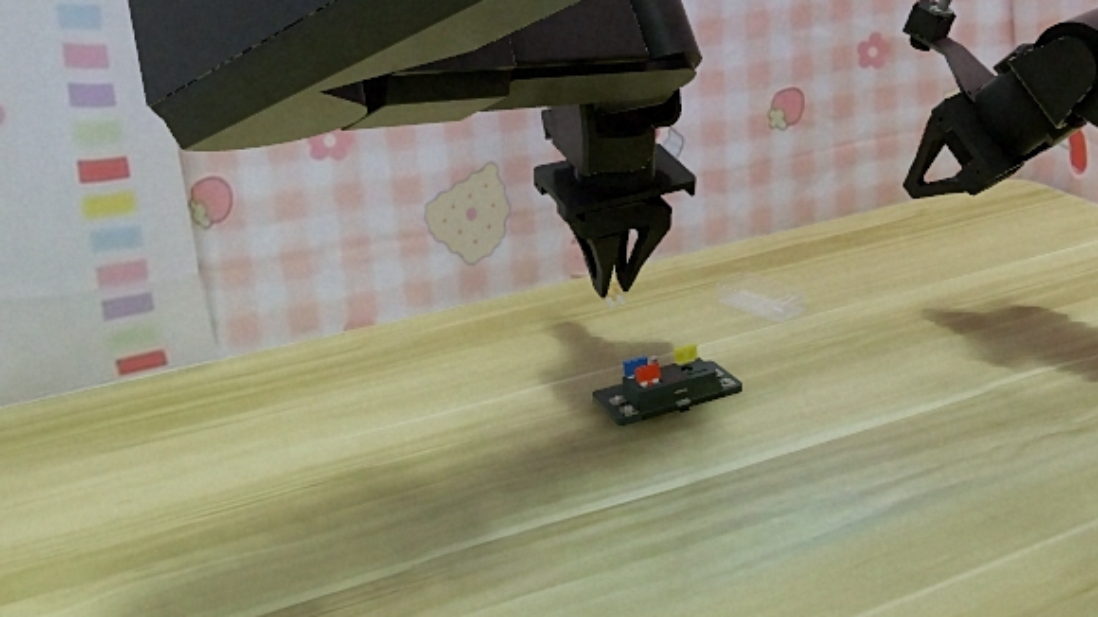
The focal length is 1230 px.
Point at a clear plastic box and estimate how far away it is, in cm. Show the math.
Pixel: (739, 286)
Edges: (717, 282), (804, 310)
Size in the image = √((804 − 717)² + (310 − 282)²) = 91 px
Actual size ≈ 7.8 cm
Depth = focal length × actual size / size in the image = 1230 × 7.8 / 91 = 105.4 cm
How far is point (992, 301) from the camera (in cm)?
99.3
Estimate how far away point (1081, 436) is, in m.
0.79
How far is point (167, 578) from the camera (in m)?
0.70
